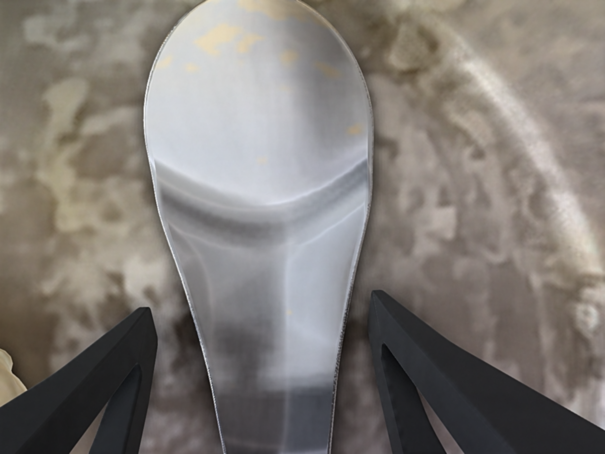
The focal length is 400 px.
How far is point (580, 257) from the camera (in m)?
0.120
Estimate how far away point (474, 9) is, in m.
0.109
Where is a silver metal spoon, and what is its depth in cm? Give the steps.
Location: (259, 261)
Edges: (162, 227), (366, 227)
Size in pixels = 366 - 162 = 204 px
Actual size ≈ 5.8 cm
Distance from the camera = focal length × actual size / size in pixels = 400 × 5.8 / 204 = 11.4 cm
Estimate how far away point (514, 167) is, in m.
0.125
